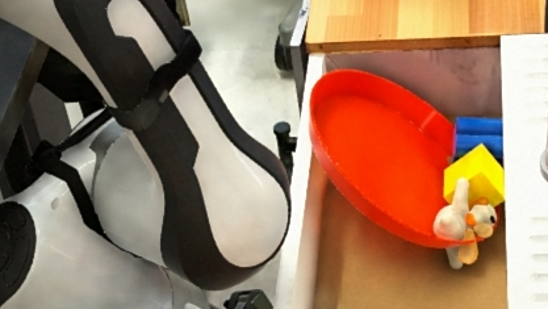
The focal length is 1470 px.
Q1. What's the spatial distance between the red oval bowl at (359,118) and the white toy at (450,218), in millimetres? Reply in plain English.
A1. Straight line: 134 millimeters.

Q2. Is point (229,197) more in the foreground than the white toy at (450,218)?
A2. yes

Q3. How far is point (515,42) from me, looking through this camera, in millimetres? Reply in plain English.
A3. Around 1195 millimeters.

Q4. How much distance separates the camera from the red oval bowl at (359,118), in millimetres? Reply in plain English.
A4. About 1204 millimeters from the camera.

